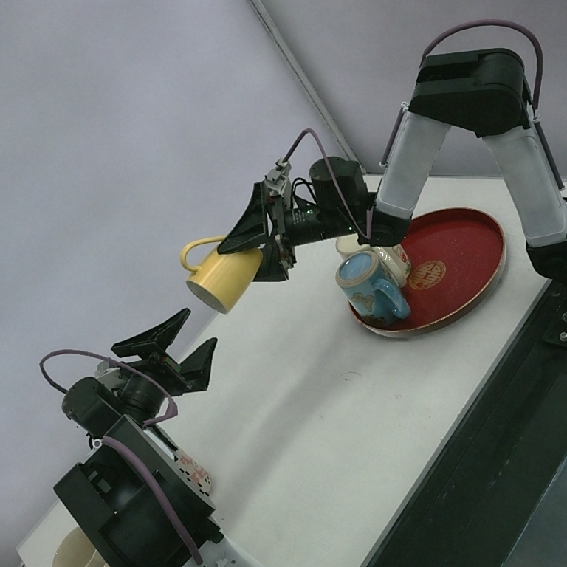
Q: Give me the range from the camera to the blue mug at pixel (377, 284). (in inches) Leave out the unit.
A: 43.8
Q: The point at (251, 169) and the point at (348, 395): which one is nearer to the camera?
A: point at (348, 395)
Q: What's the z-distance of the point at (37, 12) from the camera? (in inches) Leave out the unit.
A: 48.1
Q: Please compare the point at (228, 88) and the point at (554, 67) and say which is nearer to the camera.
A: point at (554, 67)
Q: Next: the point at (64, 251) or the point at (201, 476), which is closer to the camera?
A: point at (201, 476)
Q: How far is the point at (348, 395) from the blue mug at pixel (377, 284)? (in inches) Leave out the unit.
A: 7.5
